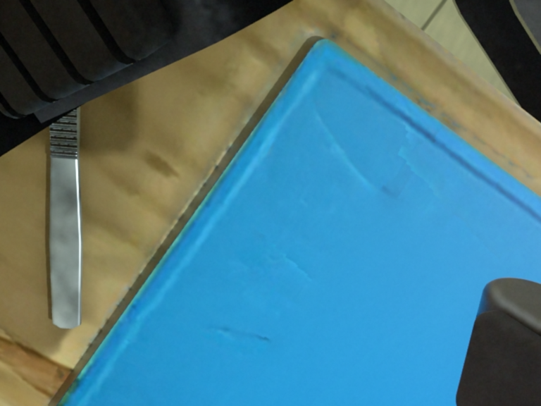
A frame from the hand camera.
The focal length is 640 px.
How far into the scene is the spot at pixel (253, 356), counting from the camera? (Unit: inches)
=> ~8.4 in.
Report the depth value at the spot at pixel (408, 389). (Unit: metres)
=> ~0.218 m.
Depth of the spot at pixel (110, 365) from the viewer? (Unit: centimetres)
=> ~21.5 cm.
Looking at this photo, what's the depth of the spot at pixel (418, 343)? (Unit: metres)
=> ~0.213 m.
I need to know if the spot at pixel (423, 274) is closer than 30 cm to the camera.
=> Yes.
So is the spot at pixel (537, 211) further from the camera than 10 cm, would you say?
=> Yes.
